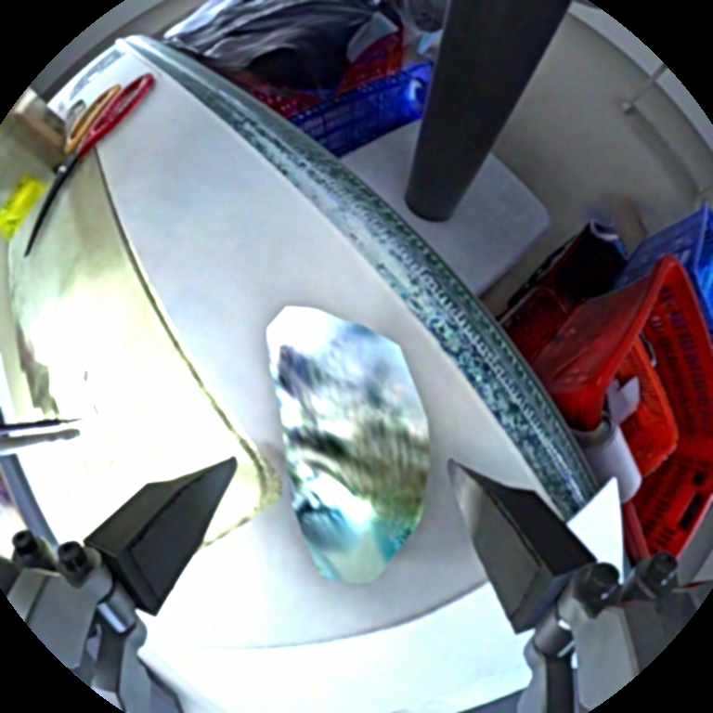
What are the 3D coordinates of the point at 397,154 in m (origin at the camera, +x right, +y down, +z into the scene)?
(0.104, -0.508, 0.611)

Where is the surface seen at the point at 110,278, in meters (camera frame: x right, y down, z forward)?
(-0.138, -0.044, 0.119)

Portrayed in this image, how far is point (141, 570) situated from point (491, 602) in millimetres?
159

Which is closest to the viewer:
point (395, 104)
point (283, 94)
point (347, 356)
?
point (347, 356)

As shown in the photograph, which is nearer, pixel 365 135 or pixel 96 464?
pixel 96 464

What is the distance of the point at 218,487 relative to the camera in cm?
7.5

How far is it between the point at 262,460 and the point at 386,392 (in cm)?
7.0

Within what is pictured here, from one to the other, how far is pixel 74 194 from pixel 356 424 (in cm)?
26.6

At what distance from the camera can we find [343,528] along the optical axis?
91mm

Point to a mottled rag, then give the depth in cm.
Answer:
[330,415], 8.0 cm

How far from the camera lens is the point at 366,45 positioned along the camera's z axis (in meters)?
0.339

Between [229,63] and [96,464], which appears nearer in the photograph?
[96,464]

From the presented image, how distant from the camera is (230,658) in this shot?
0.329ft

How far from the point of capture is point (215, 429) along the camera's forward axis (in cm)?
11.4

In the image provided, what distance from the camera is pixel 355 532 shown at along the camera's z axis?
87 millimetres

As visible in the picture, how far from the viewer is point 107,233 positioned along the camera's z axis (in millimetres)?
122

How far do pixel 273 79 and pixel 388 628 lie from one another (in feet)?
2.130

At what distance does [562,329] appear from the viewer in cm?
57.0
